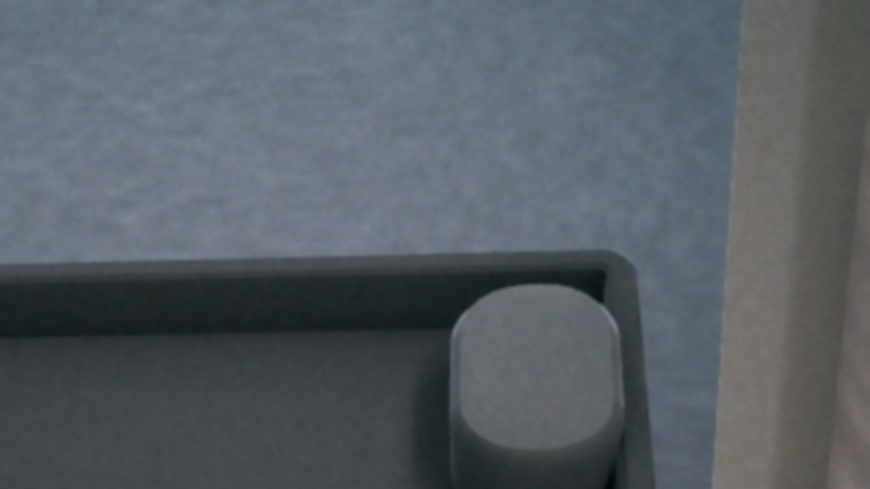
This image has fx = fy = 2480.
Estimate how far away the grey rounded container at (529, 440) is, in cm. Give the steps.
Real size: about 6.4 cm
Opposite edges: (450, 406), (623, 406)
Size in pixels = 623 - 450 = 173 px
Depth = focal length * real size / size in pixels = 2480 * 6.4 / 173 = 91.7 cm
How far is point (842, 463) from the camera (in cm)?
47.8
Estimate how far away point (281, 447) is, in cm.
97.0
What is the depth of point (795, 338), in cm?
46.0
